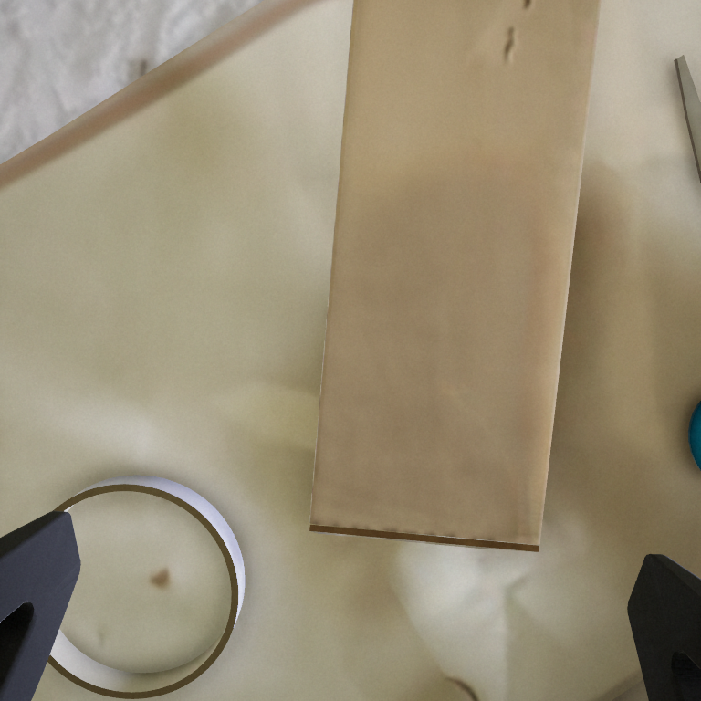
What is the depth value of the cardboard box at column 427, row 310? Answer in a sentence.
The cardboard box at column 427, row 310 sits about 6.1in away.

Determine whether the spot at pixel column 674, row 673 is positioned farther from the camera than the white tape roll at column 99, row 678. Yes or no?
No.

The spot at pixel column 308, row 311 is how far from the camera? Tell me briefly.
Around 8.6in.

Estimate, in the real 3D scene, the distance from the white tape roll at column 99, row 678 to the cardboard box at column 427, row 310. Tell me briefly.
About 7.4in apart.

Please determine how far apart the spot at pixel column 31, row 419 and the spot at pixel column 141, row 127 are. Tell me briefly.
About 4.6in.

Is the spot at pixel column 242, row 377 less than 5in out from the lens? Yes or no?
No.

